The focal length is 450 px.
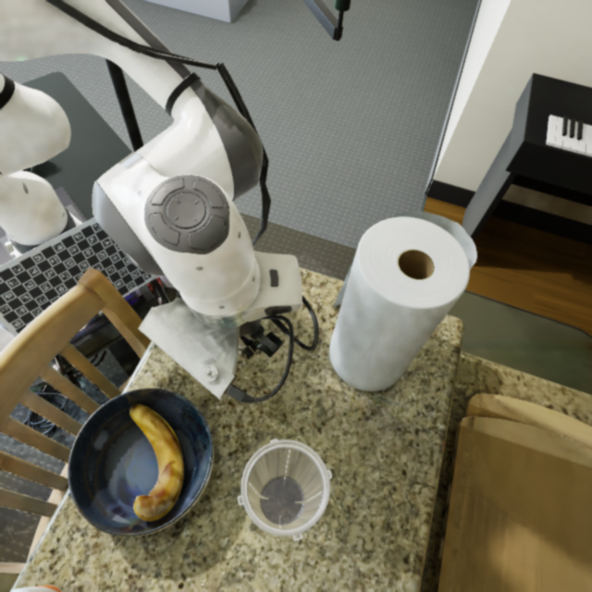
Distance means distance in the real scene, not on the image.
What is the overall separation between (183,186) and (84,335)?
73.6cm

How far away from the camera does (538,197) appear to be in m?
2.050

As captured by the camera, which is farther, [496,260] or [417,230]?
[496,260]

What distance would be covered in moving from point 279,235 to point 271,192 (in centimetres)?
26.2

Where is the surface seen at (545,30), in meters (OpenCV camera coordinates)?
(0.830, -0.882, 1.511)

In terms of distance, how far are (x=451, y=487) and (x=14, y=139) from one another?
34.28 inches

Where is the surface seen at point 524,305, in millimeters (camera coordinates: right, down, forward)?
(993, 42, 1968)

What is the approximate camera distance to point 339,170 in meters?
2.314

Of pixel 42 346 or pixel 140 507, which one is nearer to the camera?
pixel 140 507

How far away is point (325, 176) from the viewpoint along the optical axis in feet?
7.511

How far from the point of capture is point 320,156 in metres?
2.357

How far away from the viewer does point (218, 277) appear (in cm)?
39.6

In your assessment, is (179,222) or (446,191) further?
(446,191)

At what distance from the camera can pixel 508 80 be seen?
1682 mm

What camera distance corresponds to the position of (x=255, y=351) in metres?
0.668

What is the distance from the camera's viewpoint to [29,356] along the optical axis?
0.674 metres

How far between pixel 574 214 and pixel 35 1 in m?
2.243

